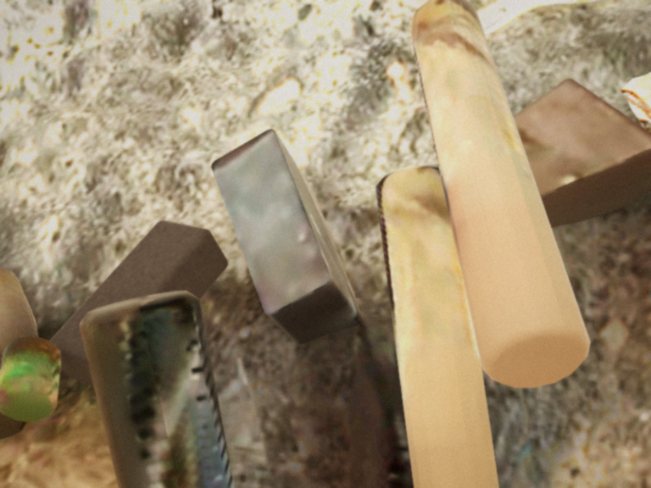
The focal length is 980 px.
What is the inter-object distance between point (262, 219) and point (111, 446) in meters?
0.124

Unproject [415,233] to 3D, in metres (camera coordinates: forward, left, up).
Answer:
(0.460, -0.042, 0.005)

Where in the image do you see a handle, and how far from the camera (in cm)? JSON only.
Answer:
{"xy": [508, 205], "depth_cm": 40.8}

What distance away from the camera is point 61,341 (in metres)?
0.501

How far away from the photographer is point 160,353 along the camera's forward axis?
41.5 centimetres

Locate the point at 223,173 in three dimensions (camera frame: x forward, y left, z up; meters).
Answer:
(0.489, 0.051, 0.035)

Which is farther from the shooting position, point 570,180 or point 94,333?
point 570,180

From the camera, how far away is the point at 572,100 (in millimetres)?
480

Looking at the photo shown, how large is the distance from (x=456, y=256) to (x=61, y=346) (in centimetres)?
20.4

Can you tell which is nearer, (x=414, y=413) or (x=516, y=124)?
(x=414, y=413)

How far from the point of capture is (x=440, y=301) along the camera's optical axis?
451 mm

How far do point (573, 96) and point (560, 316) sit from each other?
15.3 cm

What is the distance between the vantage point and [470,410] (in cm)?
43.9

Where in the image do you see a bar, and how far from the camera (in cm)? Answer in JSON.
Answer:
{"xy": [153, 357], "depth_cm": 41.3}

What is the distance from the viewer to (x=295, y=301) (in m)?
0.436

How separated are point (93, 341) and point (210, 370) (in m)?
0.054

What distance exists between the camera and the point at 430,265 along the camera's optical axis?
0.455 m

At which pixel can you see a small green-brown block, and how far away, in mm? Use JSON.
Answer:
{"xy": [26, 397], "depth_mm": 468}

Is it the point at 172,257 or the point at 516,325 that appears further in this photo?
the point at 172,257

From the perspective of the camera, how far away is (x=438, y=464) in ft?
1.421

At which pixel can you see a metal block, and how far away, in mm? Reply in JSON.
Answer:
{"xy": [269, 181], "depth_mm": 475}
